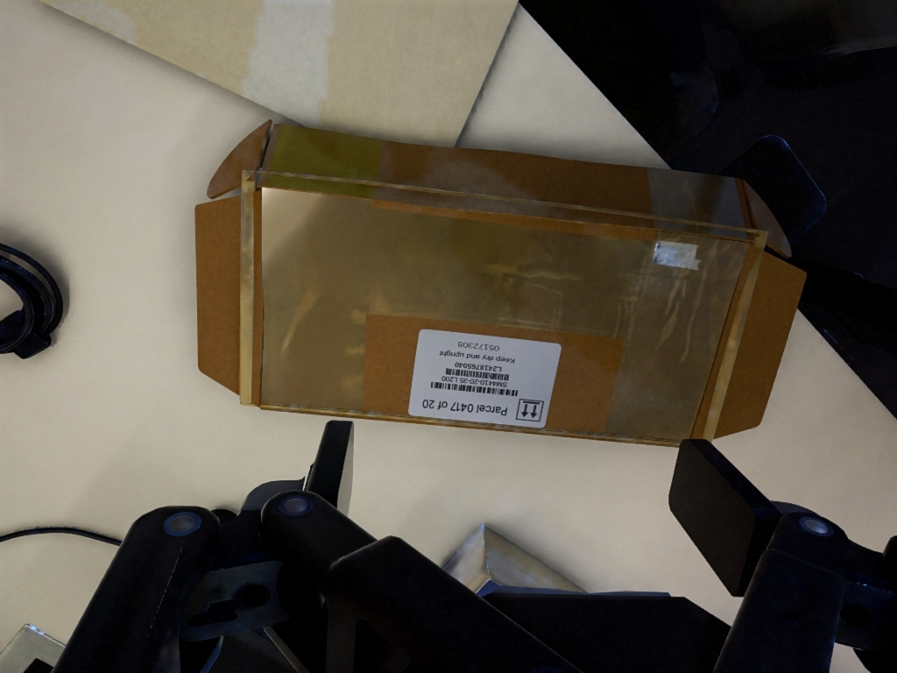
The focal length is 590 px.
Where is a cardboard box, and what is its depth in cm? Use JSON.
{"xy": [473, 336], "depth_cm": 30.7}
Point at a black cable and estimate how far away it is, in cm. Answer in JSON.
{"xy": [108, 539], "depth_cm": 39.1}
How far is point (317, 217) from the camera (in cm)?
28.5
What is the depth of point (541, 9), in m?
0.55
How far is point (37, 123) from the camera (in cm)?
31.3
